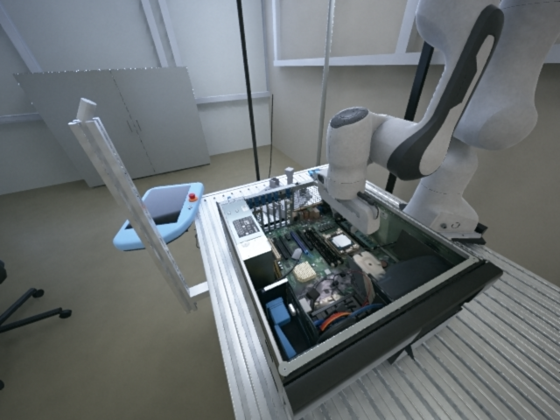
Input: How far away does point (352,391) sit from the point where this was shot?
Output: About 360 mm
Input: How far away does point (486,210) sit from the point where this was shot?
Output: About 1196 mm
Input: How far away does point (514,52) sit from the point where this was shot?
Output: About 387 mm
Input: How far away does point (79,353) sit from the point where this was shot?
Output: About 1146 mm
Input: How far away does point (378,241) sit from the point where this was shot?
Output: About 595 mm
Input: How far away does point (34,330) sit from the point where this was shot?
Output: About 1256 mm
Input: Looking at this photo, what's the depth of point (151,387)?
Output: About 1013 mm
